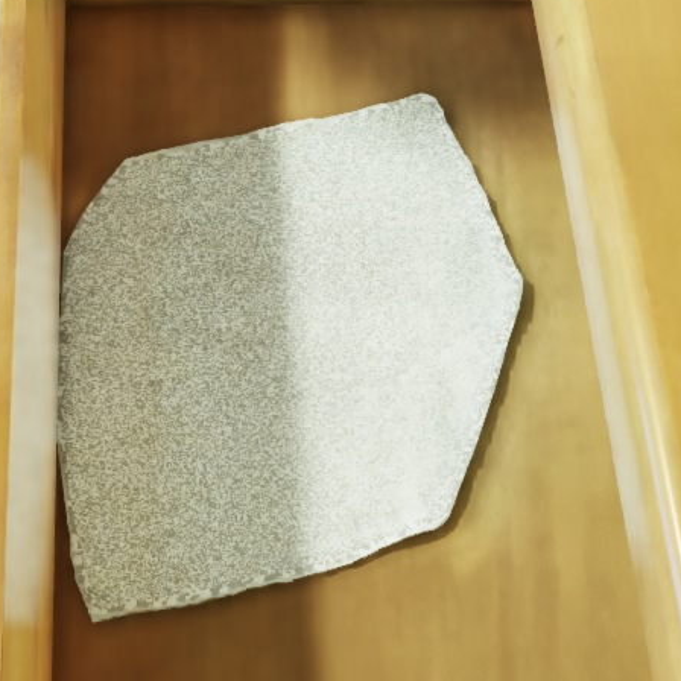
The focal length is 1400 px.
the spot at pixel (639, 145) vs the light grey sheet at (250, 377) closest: the spot at pixel (639, 145)
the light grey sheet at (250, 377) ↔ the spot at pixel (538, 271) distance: 15.5 centimeters
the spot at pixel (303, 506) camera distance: 62.0 centimeters
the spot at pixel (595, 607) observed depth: 61.0 centimeters
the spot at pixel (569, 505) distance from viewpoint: 63.2 centimeters
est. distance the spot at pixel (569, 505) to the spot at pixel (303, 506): 12.0 centimeters
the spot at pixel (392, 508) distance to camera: 62.2 centimeters
